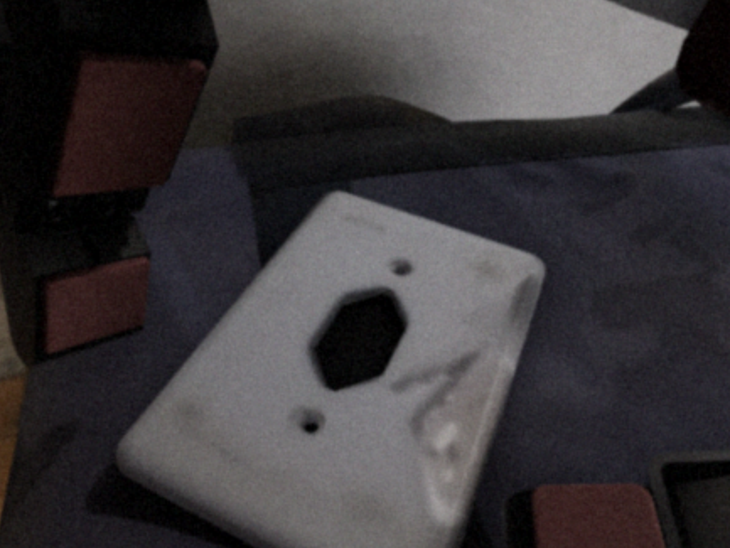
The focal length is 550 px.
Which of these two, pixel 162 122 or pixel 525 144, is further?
pixel 525 144

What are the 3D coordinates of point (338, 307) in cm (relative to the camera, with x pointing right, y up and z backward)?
(-0.8, -1.0, -16.4)

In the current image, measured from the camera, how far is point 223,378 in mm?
144

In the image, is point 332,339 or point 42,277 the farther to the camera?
point 332,339

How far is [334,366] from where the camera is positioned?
155 millimetres

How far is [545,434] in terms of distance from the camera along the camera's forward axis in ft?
0.480

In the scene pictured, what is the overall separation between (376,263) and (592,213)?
0.299 ft

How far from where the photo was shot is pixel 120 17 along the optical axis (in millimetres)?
86

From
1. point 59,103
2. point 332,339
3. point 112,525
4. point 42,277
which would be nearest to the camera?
point 59,103

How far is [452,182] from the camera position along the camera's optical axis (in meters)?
0.219

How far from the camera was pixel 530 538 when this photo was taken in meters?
0.103

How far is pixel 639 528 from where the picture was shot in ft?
0.313

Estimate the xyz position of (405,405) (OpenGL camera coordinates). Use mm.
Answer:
(10, -34, -143)

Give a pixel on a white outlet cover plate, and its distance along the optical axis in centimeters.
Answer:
[464,322], 16.3 centimeters

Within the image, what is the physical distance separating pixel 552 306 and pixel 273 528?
0.108 m

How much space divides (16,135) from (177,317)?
80mm

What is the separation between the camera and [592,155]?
9.39 inches

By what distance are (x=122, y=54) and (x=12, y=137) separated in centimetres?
2.9
